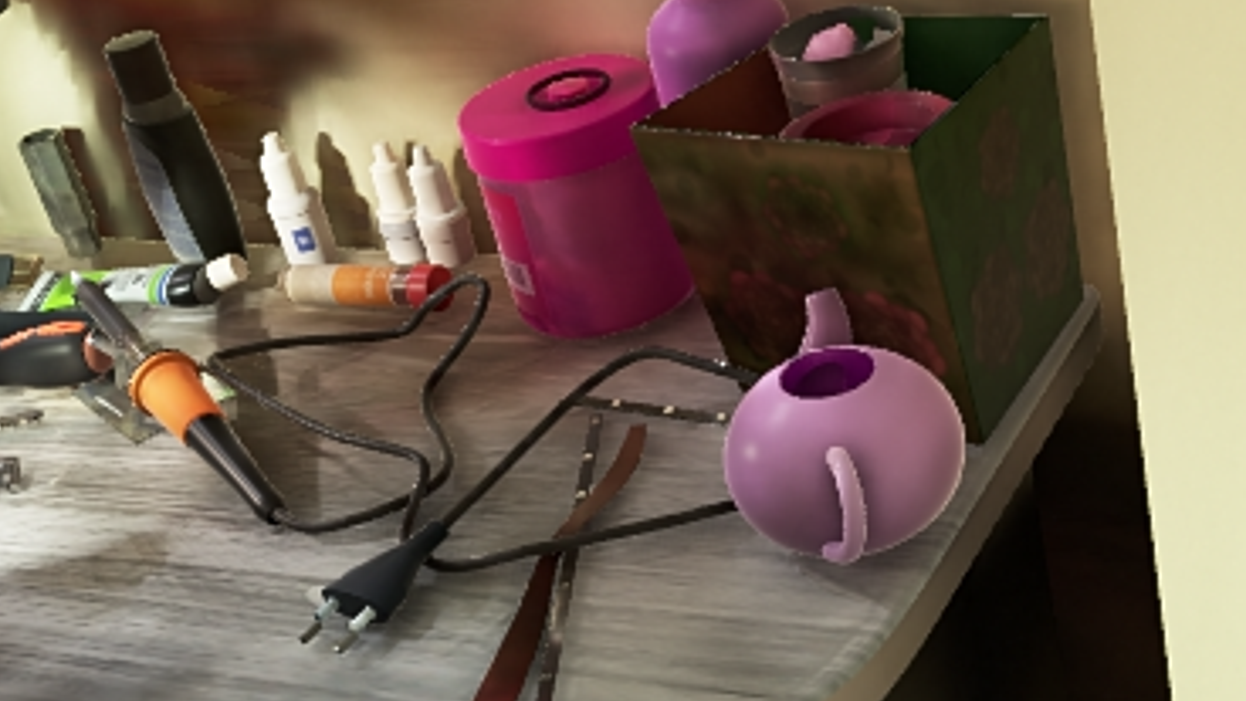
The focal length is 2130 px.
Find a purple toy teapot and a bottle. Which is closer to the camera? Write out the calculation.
Purple toy teapot: pixel (871, 414), depth: about 75.6 cm
Bottle: pixel (167, 177), depth: about 107.1 cm
Depths: 75.6 < 107.1
Closer to the camera: purple toy teapot
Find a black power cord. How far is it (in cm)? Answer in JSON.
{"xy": [380, 587], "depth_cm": 80.6}
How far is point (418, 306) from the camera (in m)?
1.017
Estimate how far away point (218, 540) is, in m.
0.890
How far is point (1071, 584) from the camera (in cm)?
105.7
